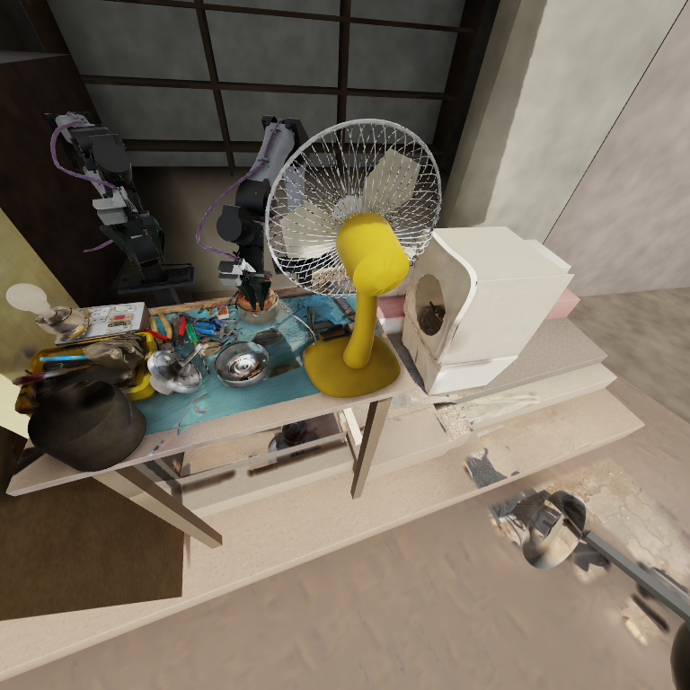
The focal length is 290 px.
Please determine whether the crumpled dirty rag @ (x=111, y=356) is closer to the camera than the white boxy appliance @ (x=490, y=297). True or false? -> true
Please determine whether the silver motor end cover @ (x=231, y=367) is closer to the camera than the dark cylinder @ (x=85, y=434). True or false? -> false
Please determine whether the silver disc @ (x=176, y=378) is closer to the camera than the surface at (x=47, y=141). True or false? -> true
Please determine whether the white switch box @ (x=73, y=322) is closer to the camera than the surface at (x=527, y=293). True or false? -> true
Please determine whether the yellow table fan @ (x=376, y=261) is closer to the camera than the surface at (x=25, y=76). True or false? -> true
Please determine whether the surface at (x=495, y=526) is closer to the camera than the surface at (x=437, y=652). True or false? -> false
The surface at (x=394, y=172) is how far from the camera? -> ~18.5 in
